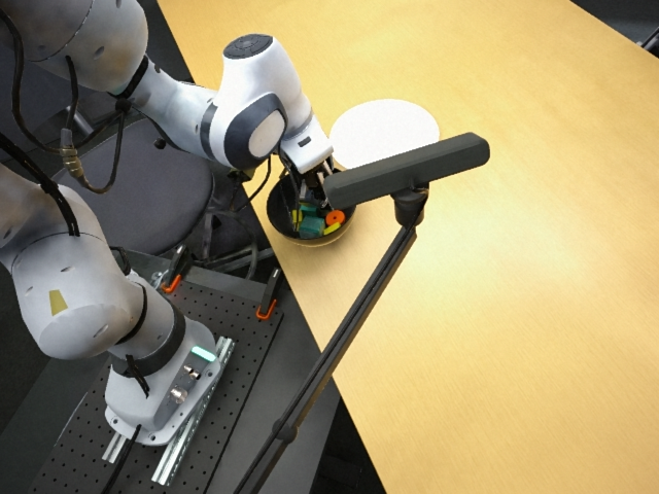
If I'm looking through this camera, how far away is pixel 536,434? -> 65cm
Give me the direct distance from pixel 549,266 to pixel 536,434. -> 28cm
From this vantage point, how far off is pixel 628,149? -> 88cm
Compute the depth of pixel 403,109 in camera coordinates. -> 102cm
Is it pixel 575,386 or pixel 549,266 that's closer to the camera? -> pixel 575,386
i need the depth for pixel 76,96 -> 42cm
If you stretched a string from pixel 628,149 straight to pixel 473,22, how long would it be? -> 51cm
Camera-to-pixel 473,22 range? -> 115cm
